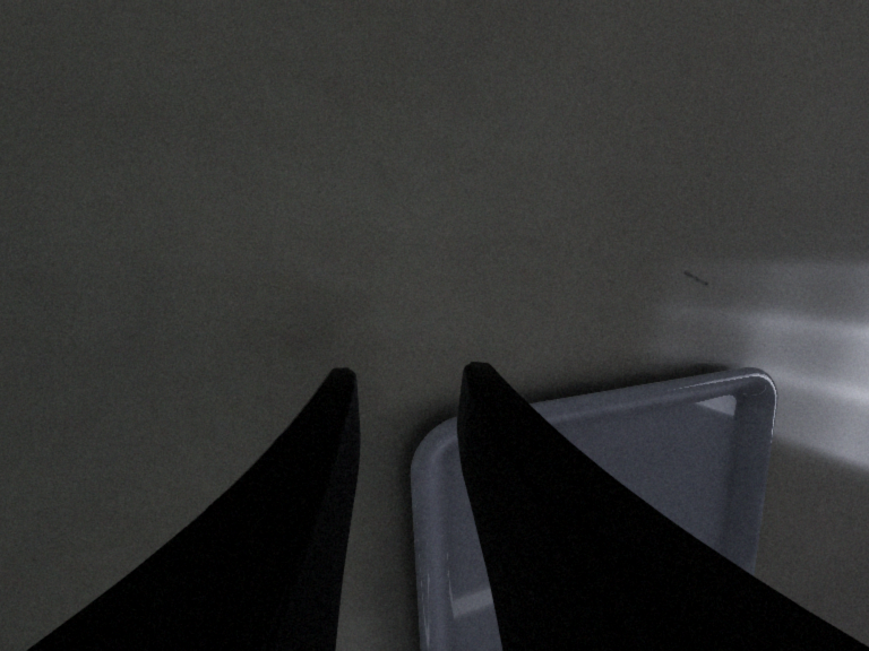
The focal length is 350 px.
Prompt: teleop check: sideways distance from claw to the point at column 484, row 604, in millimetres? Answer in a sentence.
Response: The off-center distance of the point at column 484, row 604 from the gripper centerline is 53 millimetres right.

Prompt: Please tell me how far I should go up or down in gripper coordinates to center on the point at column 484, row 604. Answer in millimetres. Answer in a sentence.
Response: For the arm to point straight at the point at column 484, row 604, its up/down shift in the gripper's own frame is 200 millimetres down.

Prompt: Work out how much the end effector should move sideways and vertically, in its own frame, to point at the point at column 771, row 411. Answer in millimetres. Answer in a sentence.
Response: The in-plane displacement from the gripper axis to the point at column 771, row 411 amounts to 252 millimetres right and 108 millimetres down.

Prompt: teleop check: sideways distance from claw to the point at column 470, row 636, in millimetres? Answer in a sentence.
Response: The off-center distance of the point at column 470, row 636 from the gripper centerline is 44 millimetres right.

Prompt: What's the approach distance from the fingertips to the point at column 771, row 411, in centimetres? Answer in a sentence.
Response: To be level with the point at column 771, row 411, the gripper must still advance 11.8 centimetres.

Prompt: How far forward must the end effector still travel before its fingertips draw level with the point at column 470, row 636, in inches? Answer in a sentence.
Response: Along the tool axis, the point at column 470, row 636 sits beyond the tool tip by 1.5 inches.

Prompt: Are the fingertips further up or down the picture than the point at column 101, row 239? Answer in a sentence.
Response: The fingertips are further down in the picture.

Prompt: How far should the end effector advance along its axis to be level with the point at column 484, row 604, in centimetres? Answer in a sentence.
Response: The forward offset of the point at column 484, row 604 from the gripper's fingertips along the gripper's axis is 4.7 centimetres.

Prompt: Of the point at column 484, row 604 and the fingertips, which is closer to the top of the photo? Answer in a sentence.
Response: The fingertips are nearer the top of the photo than the point at column 484, row 604.

